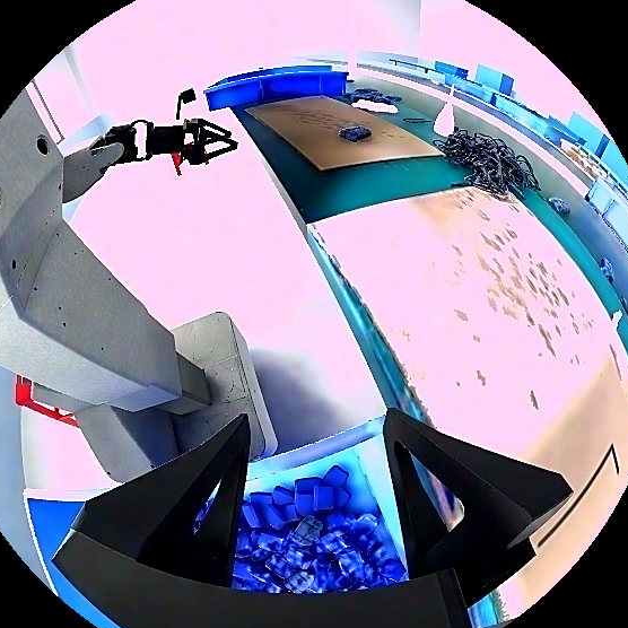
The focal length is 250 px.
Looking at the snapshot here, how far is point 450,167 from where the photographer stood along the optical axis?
29.6cm

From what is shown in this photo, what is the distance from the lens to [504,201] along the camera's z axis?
0.253m

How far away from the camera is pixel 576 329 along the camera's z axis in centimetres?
15.9

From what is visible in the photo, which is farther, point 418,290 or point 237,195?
point 237,195

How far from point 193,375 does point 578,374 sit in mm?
759

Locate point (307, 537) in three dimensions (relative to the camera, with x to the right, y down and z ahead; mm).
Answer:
(-4, 340, 276)

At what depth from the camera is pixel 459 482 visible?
0.044 metres

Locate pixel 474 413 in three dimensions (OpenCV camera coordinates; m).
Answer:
(0.109, 0.065, 0.136)

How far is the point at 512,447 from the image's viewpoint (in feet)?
0.392

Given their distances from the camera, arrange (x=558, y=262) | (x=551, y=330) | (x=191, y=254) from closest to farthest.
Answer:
1. (x=551, y=330)
2. (x=558, y=262)
3. (x=191, y=254)

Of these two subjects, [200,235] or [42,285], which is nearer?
[42,285]

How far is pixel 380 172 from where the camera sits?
0.914ft

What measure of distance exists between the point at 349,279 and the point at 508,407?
15.7 cm

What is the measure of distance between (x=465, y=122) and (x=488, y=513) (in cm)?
87.7

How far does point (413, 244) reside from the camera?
0.680ft

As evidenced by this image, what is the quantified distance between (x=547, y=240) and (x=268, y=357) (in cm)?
96.0

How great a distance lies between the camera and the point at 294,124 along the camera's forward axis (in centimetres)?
37.6
